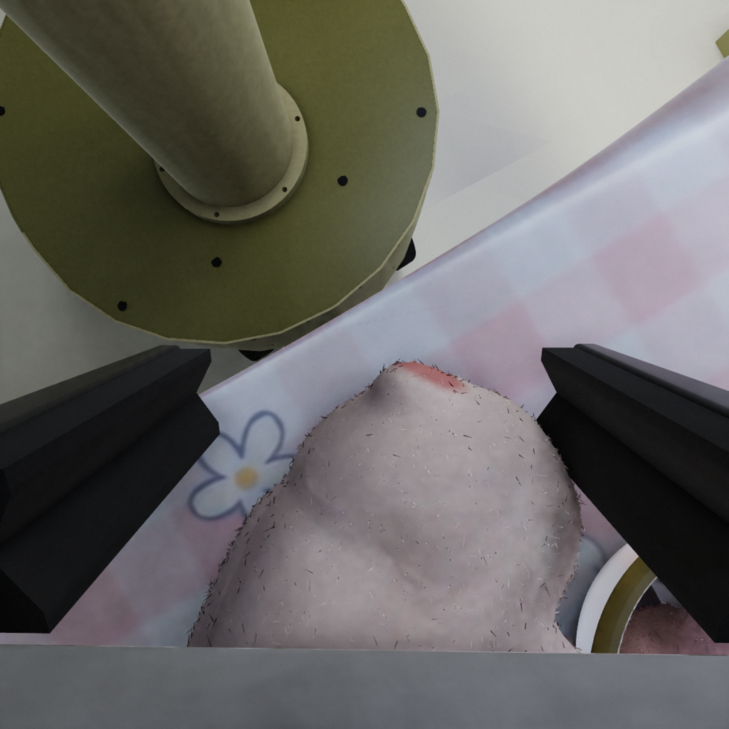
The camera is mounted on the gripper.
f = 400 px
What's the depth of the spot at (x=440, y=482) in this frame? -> roughly 68 mm
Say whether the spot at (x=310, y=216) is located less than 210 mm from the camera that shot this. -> no
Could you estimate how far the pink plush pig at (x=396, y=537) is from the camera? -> roughly 66 mm
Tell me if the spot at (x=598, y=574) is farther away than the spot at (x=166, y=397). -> yes
